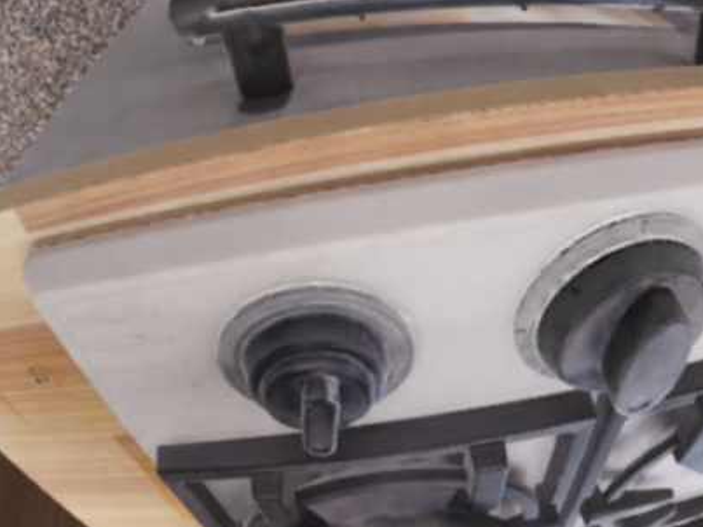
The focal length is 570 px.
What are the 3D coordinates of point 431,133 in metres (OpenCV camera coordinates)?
(0.017, -0.027, 0.114)

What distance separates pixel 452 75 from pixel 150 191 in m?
0.097

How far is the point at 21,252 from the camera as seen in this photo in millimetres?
126

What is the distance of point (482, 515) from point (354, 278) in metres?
0.095

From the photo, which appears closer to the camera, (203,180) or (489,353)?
(203,180)

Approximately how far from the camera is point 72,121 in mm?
163

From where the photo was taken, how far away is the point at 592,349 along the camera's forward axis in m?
0.126

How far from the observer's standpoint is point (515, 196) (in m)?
0.115

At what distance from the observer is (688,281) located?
114mm

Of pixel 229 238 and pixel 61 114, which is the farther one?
pixel 61 114

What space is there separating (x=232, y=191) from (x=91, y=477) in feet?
0.508

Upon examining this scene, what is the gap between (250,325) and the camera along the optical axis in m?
0.126

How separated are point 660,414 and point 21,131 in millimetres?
753

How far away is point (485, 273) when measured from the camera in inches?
4.92

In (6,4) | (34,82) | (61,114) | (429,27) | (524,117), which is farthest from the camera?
(34,82)

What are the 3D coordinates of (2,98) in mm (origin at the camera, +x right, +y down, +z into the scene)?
(-443, -216, 613)

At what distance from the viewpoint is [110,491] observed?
212 mm
